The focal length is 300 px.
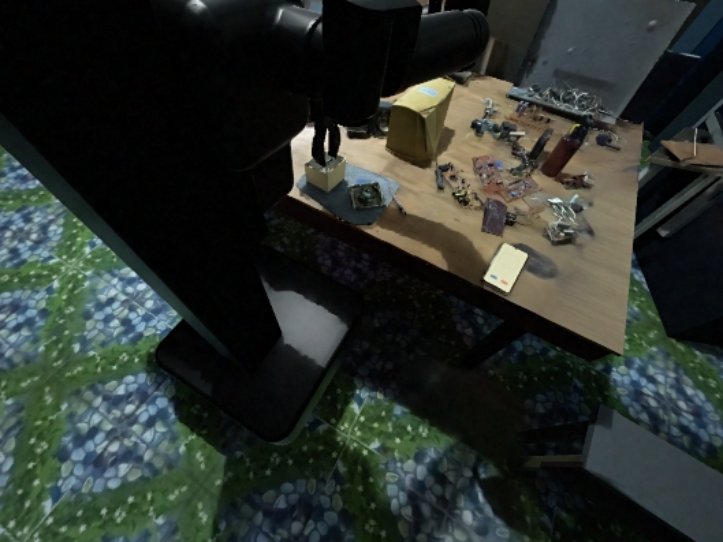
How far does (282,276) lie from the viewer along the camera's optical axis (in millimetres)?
1231

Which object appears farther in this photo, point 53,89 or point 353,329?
point 353,329

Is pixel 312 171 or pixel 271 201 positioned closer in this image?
pixel 271 201

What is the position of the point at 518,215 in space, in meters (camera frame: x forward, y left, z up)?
(0.954, -0.469, 0.167)

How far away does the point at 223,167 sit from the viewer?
1.527 feet

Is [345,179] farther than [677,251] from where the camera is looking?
No

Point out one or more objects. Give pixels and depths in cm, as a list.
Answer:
- reddish-brown bottle (562, 157): 100.2 cm
- large grey rectangular panel (611, 33): 113.1 cm
- phone (499, 266): 83.6 cm
- blue-grey cloth (339, 198): 93.1 cm
- brown circuit board (517, 191): 101.0 cm
- yellow speaker box (424, 101): 96.9 cm

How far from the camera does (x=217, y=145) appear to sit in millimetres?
430

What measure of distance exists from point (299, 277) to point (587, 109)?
4.381 feet

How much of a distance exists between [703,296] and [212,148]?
212.7cm

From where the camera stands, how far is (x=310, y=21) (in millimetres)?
380

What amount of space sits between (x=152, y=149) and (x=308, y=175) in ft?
1.94

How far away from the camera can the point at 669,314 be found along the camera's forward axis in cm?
165.1

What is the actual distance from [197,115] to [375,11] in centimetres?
25.7

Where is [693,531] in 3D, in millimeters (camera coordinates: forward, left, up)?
(762, -791, -631)

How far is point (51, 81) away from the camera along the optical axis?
26.0cm

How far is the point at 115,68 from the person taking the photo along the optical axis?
30.0 cm

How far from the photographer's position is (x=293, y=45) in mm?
385
